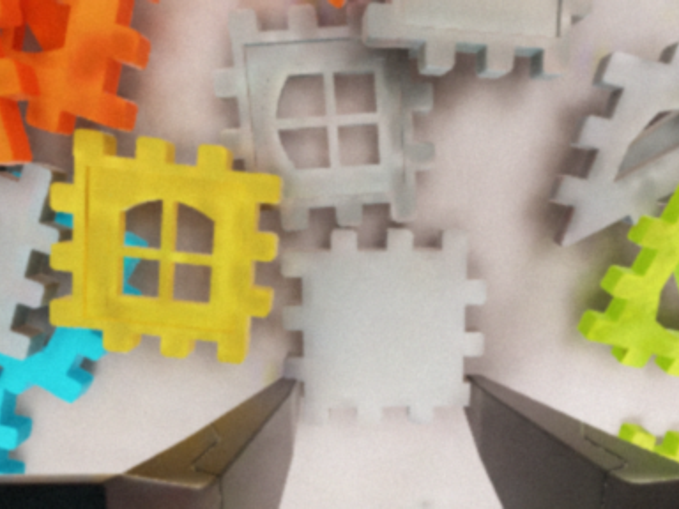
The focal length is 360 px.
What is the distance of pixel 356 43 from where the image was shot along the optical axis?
9.0 cm

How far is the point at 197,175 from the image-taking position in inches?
3.50

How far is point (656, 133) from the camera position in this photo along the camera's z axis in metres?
0.088

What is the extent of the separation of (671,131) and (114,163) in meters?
0.136

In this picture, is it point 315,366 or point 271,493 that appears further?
point 315,366

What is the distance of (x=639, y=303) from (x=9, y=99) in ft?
0.510

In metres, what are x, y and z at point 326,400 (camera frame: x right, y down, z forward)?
(-0.003, 0.040, 0.100)

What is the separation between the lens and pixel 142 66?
85 millimetres

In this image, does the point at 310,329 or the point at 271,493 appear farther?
the point at 310,329

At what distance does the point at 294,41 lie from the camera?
90 millimetres

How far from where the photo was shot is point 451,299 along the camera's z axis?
0.312ft

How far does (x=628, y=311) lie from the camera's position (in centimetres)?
9.3

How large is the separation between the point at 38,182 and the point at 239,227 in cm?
4.8

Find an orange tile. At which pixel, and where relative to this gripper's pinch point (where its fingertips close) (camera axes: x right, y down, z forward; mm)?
(78, 83), offset (-67, -77, -23)

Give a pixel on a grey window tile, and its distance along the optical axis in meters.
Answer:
(283, 60), 0.091 meters

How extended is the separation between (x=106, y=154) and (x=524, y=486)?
0.119 meters

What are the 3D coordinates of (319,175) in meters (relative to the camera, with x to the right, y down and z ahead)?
(-0.005, -0.020, 0.095)

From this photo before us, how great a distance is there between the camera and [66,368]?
102 mm
